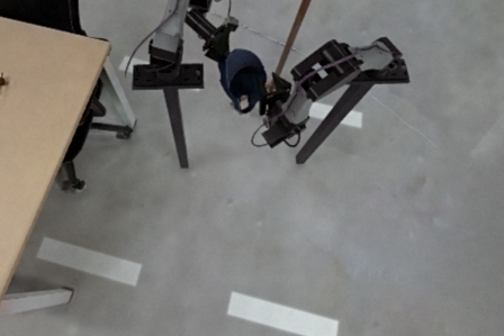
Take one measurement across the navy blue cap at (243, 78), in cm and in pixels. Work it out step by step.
True size: about 14.7 cm
Edge pixels: (223, 89), (264, 69)
Apparent size = sqrt((264 - 223)^2 + (89 - 69)^2) = 46 px
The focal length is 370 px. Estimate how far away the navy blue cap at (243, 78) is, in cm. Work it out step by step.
Depth = focal length * true size / apparent size = 370 * 14.7 / 46 = 118.2 cm
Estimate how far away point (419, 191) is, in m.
1.979
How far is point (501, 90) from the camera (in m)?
2.239
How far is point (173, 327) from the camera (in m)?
1.696
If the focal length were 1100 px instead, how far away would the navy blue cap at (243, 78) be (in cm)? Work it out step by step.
Depth = focal length * true size / apparent size = 1100 * 14.7 / 46 = 351.5 cm
